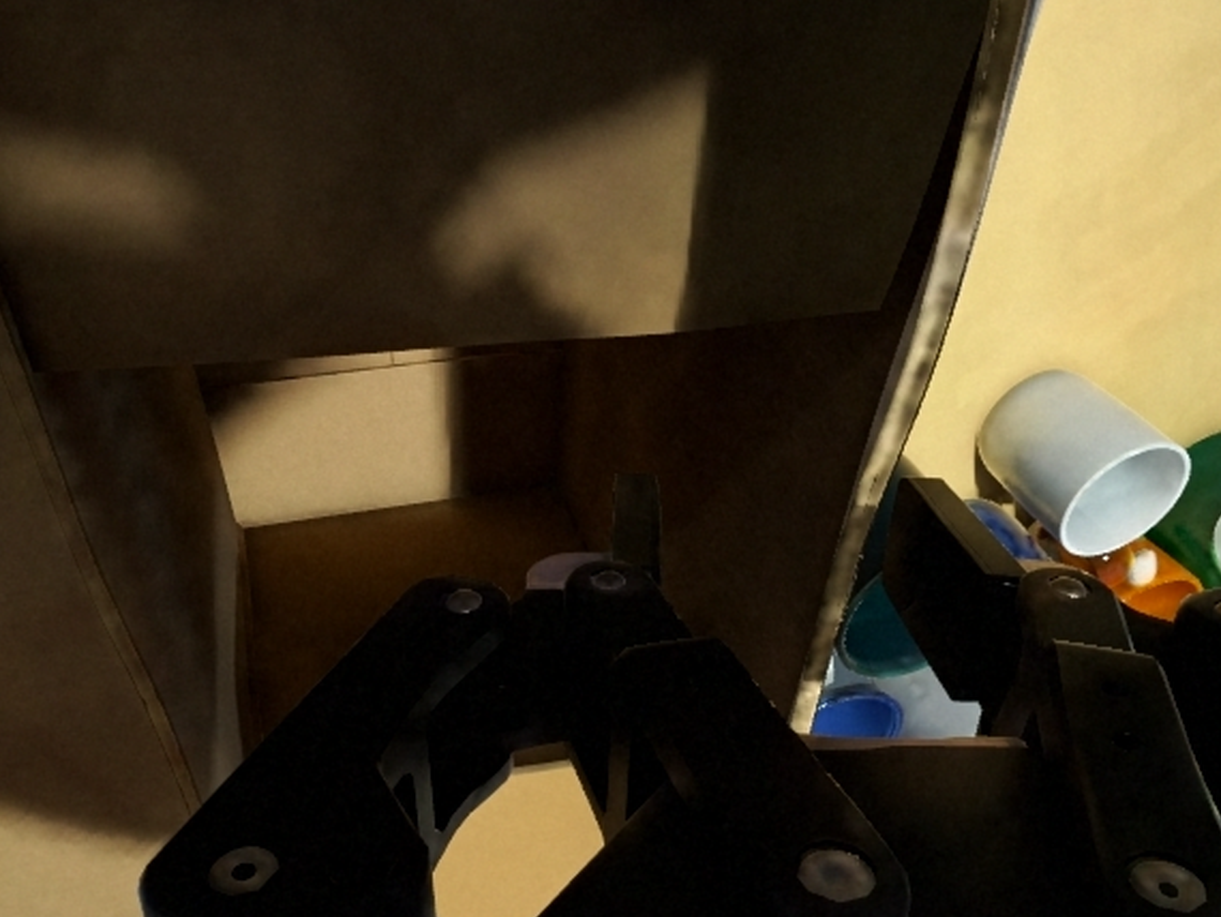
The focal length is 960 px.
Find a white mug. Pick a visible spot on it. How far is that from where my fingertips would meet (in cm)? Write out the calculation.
Where the fingertips would meet: at (767, 520), depth ≈ 17.1 cm
White mug: at (1065, 457), depth ≈ 51.9 cm
Forward = object depth - fingertip depth = 51.9 - 17.1 = 34.8 cm
Right of the fingertips ≈ 23.3 cm
Down from the fingertips ≈ -5.3 cm
Straight-line distance = sqrt(forward^2 + right^2 + down^2) = sqrt(34.8^2 + 23.3^2 + (-5.3)^2) = 42.2 cm
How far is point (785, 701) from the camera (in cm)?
29.4
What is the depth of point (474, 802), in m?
0.12
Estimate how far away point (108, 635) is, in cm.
18.6
